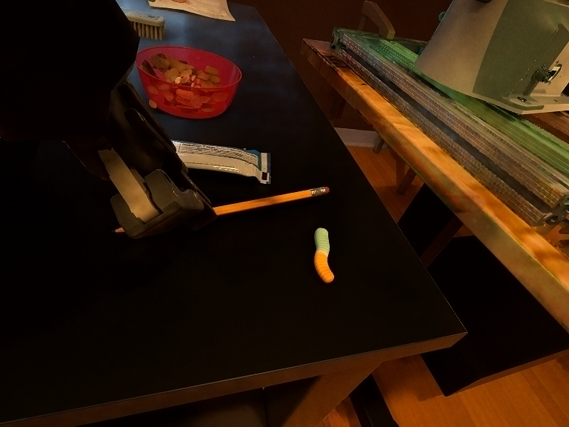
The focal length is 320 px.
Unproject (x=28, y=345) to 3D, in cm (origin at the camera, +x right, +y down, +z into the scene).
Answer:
(-13.7, 7.1, 17.2)

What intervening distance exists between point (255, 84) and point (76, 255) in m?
0.37

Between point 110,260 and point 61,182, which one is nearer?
point 110,260

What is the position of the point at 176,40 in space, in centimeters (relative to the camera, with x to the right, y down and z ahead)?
(-18.9, -30.3, 56.3)

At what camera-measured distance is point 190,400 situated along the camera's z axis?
0.19m

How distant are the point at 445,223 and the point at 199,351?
518 mm

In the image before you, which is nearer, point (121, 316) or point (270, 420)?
point (121, 316)

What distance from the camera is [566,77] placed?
0.41m

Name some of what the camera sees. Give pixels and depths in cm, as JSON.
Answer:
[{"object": "green orange gummy worm", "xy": [328, 278], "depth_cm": 24.0}, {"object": "blue white packet", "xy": [226, 163], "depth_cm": 30.6}, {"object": "yellow pencil", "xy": [295, 197], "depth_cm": 28.7}]

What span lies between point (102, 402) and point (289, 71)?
0.55m

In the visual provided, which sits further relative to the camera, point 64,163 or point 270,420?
point 270,420

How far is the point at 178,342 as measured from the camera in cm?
19.0

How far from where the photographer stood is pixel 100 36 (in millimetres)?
118

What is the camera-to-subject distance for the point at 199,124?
37.4 cm

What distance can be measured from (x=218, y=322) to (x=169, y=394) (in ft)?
0.15

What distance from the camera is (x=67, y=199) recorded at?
0.25 m

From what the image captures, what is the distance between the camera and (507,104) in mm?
366

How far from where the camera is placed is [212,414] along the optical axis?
416 mm
